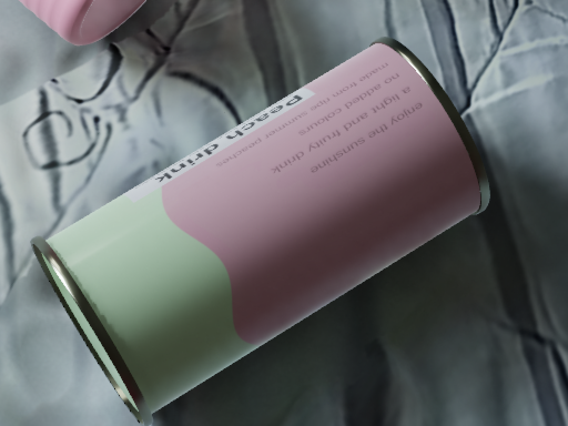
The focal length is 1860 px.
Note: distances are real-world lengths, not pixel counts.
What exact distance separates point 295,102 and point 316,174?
2.9 cm

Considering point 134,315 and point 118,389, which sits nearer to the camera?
point 134,315

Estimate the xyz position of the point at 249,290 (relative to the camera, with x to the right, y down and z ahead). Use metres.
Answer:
(-0.010, 0.023, 0.552)

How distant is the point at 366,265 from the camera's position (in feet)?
1.871

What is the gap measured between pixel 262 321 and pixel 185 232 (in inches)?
1.44

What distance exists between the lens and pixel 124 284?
0.544m

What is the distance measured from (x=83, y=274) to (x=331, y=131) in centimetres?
8.6

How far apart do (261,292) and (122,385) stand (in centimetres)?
5.7

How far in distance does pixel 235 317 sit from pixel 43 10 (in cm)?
12.4

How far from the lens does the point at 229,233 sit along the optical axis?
54.9cm

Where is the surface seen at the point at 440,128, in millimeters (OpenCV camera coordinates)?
(48, -26, 563)

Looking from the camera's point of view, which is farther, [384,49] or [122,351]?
[384,49]

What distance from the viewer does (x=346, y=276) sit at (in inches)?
22.37

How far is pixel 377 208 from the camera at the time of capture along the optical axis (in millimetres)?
560

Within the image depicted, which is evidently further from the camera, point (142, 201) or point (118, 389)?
point (118, 389)

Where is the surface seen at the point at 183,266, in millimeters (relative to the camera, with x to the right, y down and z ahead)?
(-30, 16, 546)

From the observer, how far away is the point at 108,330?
54.1cm

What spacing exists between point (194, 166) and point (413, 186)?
0.067m

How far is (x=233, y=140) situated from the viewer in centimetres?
56.8

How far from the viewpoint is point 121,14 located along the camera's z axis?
2.062 ft

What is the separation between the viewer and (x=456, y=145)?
0.564 meters
